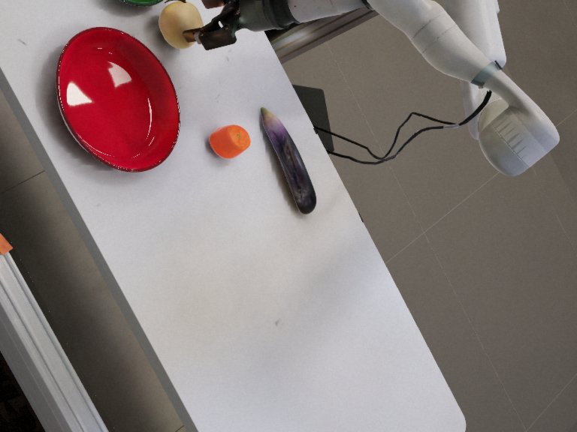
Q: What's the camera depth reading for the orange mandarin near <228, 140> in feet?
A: 7.9 ft.
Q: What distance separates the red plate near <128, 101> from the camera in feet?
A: 7.7 ft.
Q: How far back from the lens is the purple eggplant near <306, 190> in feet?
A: 8.3 ft.
